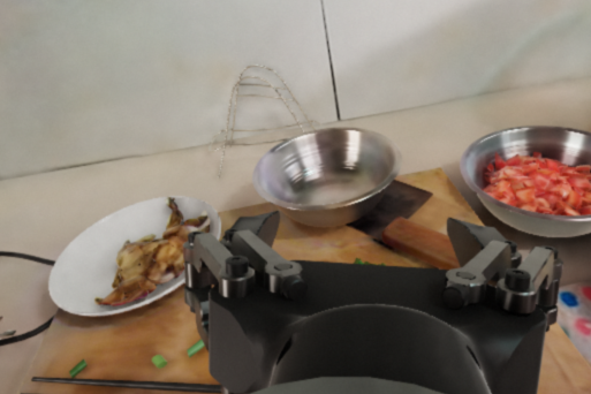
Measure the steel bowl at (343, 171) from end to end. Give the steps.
Real span: about 15.7 cm
Opposite edges: (252, 176), (396, 176)
Span in the image = 396 - 252 = 144 px
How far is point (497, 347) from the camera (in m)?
0.11
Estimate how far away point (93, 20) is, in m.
0.65
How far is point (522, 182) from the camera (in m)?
0.49
